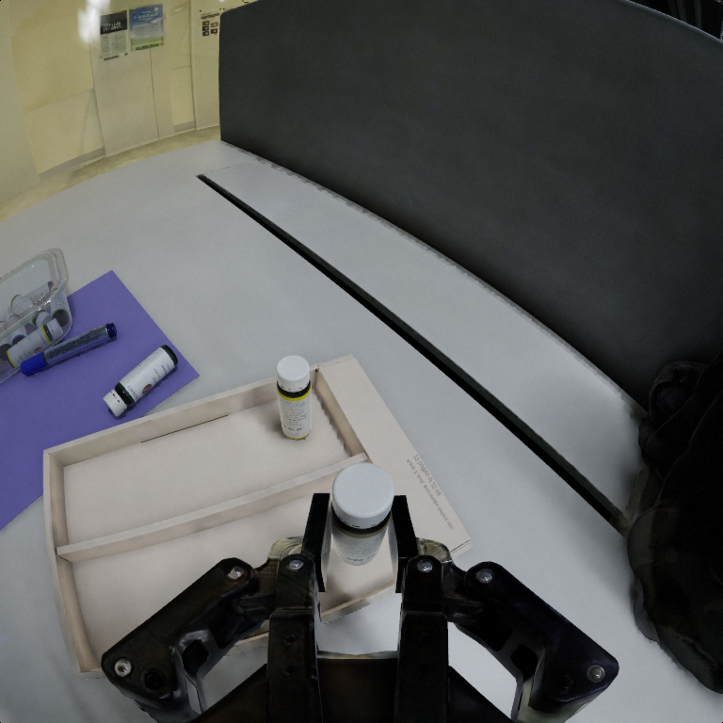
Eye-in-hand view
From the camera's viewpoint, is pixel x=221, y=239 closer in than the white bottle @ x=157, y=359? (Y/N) N
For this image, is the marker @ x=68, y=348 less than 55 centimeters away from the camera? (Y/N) Y
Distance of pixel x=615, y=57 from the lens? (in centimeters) 18.0 centimeters
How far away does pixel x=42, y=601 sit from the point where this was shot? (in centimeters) 14.3 centimeters
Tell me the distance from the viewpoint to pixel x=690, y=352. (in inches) 10.3 inches
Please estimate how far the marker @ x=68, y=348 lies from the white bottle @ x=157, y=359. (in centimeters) 12.9 centimeters
